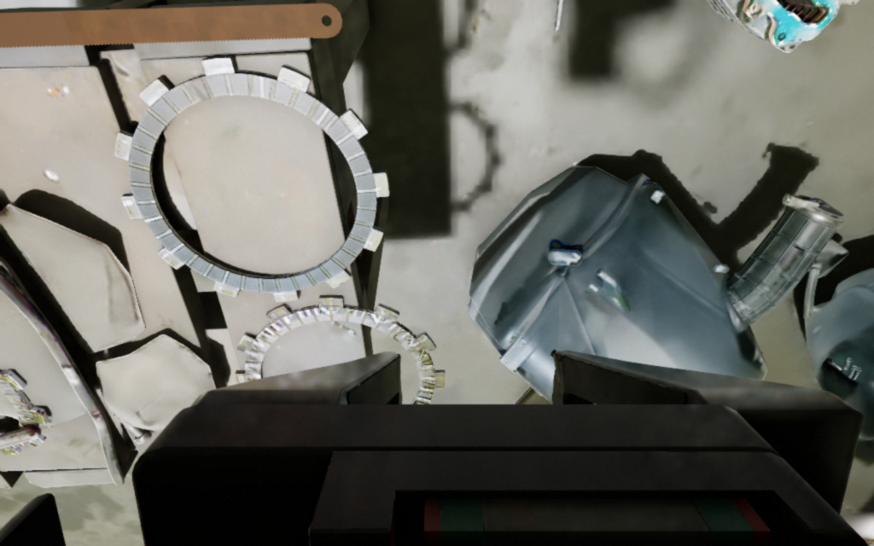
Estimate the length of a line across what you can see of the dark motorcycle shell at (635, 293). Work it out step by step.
True size ≈ 28.6 cm
Edge pixels: (472, 271), (768, 312)
Apparent size = √((768 − 472)² + (312 − 271)²) = 299 px
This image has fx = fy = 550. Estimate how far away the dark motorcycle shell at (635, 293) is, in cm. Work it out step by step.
Depth = focal length × true size / apparent size = 550 × 28.6 / 299 = 52.6 cm
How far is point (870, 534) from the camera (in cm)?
100.6
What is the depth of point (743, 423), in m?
0.061
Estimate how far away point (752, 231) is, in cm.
64.1
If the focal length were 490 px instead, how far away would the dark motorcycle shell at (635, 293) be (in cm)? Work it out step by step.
Depth = focal length × true size / apparent size = 490 × 28.6 / 299 = 46.9 cm
